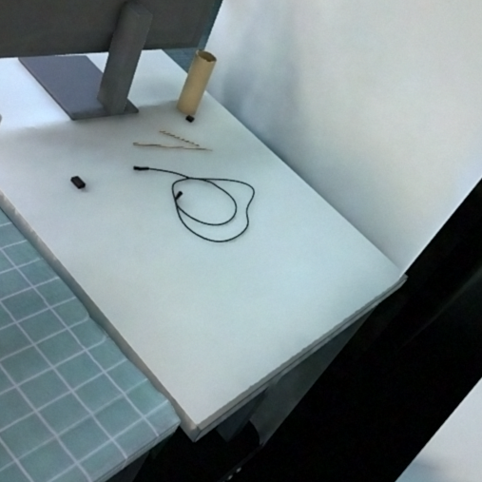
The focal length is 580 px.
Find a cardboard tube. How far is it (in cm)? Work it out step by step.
Position in the image: (199, 70)
Edge pixels: (184, 113), (208, 51)
Apparent size = √((208 − 184)² + (113 − 51)²) = 66 px
Actual size ≈ 14.2 cm
Depth = focal length × actual size ÷ apparent size = 580 × 14.2 ÷ 66 = 124.8 cm
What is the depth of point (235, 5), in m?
1.317
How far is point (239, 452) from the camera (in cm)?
158.1
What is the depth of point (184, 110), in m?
1.257
